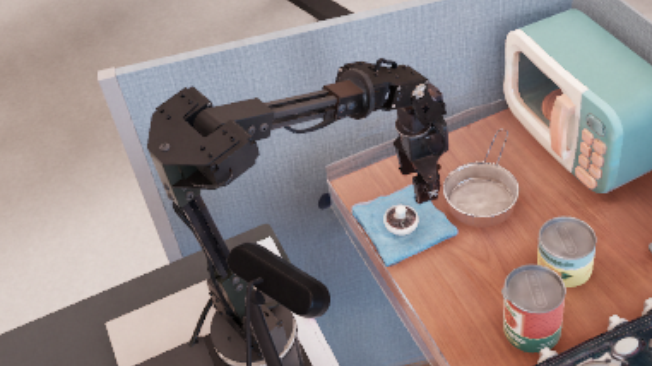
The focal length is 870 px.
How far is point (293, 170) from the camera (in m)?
1.364
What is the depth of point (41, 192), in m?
2.362
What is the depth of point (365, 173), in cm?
124.9
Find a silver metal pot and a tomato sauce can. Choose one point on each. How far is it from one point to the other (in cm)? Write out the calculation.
Silver metal pot: at (471, 197), depth ≈ 118.5 cm
Tomato sauce can: at (538, 313), depth ≈ 95.1 cm
Difference in the image plane ≈ 10.7 cm
Depth difference = 118.5 - 95.1 = 23.4 cm
Total distance = √(difference in the image plane² + depth difference²) = √(10.7² + 23.4²) = 25.7 cm
